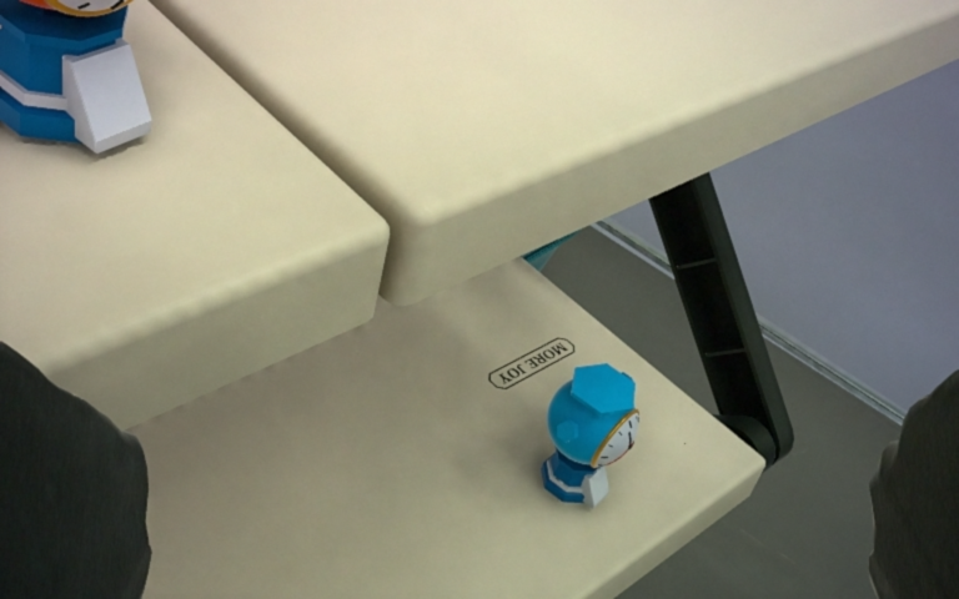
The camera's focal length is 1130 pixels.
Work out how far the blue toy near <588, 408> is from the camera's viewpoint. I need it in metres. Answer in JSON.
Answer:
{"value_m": 0.361}
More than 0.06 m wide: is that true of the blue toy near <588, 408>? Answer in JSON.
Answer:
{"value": false}
